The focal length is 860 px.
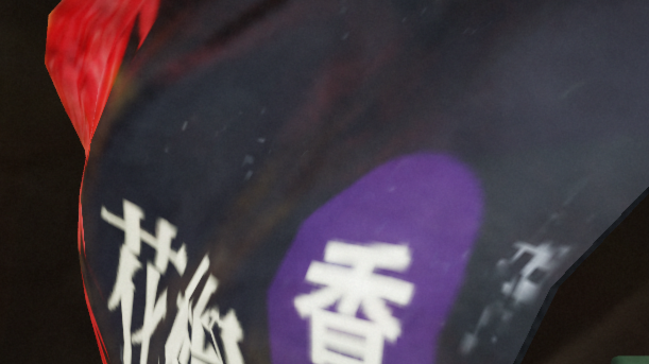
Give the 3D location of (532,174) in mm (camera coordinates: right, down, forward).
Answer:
(18, -1, 76)

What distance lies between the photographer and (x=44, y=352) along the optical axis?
0.283 metres

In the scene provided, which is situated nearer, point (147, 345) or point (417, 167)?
point (417, 167)

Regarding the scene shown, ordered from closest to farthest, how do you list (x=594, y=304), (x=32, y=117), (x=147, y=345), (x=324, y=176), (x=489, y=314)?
(x=489, y=314), (x=324, y=176), (x=147, y=345), (x=594, y=304), (x=32, y=117)

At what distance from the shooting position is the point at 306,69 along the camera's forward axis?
4.63 inches

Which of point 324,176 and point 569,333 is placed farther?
point 569,333

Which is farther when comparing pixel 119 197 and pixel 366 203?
pixel 119 197

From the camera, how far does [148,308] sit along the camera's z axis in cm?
13.4

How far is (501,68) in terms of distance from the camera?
0.283 feet

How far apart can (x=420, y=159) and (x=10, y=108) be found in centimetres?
24.8

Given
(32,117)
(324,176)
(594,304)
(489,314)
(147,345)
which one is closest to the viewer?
(489,314)

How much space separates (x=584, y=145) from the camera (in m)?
0.075

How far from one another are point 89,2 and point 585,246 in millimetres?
129

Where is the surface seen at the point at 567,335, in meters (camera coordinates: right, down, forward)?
(0.051, 0.032, 0.184)

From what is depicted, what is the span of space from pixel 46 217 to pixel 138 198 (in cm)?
16.5

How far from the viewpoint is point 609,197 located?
0.070 metres

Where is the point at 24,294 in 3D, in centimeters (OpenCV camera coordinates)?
(-10.4, 3.9, 29.1)

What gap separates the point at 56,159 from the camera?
0.284 metres

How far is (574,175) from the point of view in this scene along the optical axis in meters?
0.074

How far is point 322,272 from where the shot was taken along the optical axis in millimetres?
89
